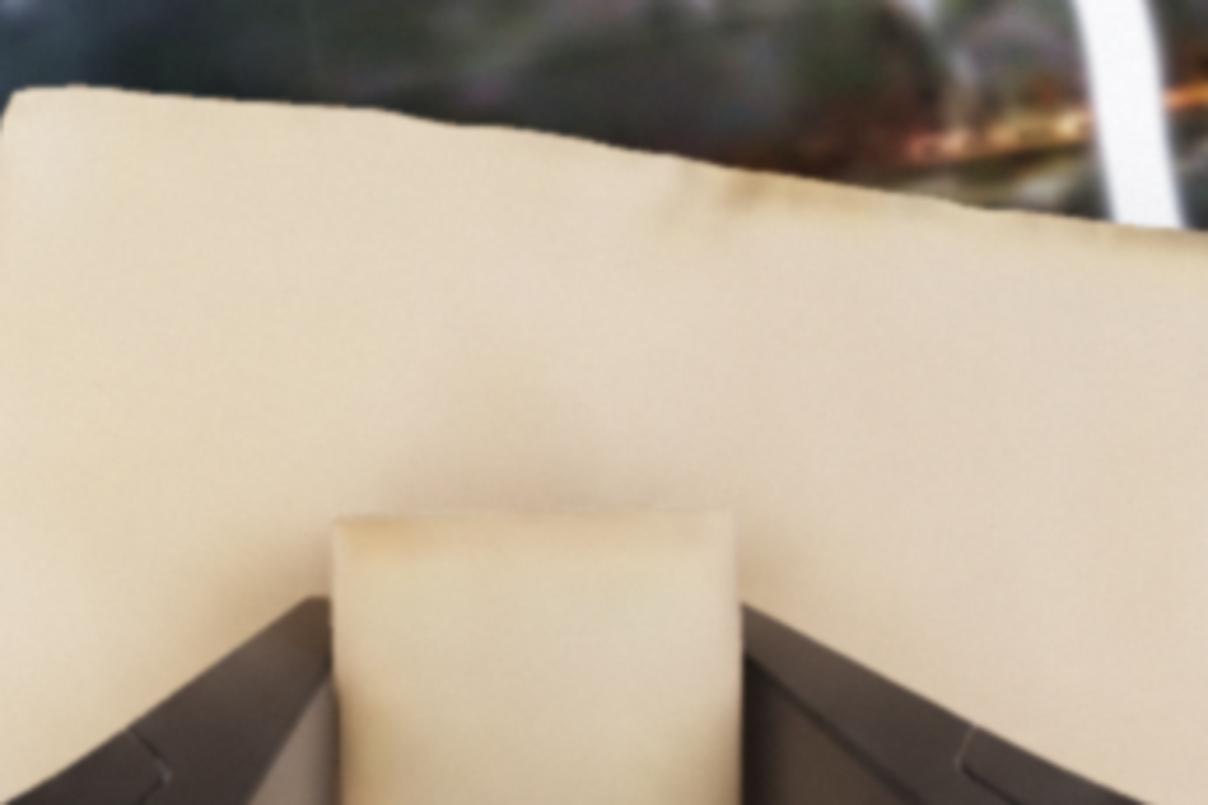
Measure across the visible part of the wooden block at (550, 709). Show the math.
Real size ≈ 3.0 cm
Opposite edges: (336, 716), (742, 703)
Apparent size = √((742 − 336)² + (716 − 703)²) = 406 px
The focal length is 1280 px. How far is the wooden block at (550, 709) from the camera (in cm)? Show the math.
Distance = focal length × real size ÷ apparent size = 1280 × 3.0 ÷ 406 = 9.5 cm
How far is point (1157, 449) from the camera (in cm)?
13.4
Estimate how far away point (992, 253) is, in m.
0.132
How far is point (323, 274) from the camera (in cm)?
12.4
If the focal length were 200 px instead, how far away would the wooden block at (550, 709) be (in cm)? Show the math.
Distance = focal length × real size ÷ apparent size = 200 × 3.0 ÷ 406 = 1.5 cm
